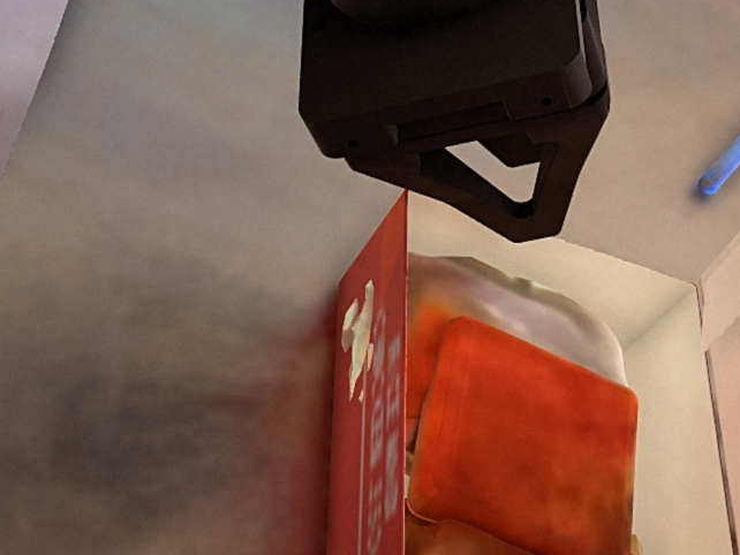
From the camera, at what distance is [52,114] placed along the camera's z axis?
439 millimetres

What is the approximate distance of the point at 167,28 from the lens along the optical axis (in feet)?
1.577

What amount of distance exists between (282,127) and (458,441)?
146mm

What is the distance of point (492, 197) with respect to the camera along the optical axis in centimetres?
39.3

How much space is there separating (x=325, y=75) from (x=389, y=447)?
101 mm

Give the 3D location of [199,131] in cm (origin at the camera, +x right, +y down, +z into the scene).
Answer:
(-5.4, -4.6, 46.1)

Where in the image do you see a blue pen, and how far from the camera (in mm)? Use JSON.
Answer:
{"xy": [724, 161], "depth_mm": 566}

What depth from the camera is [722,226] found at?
555mm

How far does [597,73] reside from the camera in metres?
0.333

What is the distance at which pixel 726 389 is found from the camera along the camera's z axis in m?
0.417

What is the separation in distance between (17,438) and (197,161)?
11.7 centimetres

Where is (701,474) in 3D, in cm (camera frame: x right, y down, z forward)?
(9.7, 5.8, 41.7)

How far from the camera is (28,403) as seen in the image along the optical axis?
15.02 inches

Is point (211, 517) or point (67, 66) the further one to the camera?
point (67, 66)

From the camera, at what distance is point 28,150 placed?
0.427 m

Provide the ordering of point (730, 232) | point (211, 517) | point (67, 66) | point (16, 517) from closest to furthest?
point (16, 517) < point (211, 517) < point (67, 66) < point (730, 232)

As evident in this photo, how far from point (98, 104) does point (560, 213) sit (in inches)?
5.90

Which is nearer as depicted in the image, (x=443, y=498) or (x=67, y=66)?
(x=443, y=498)
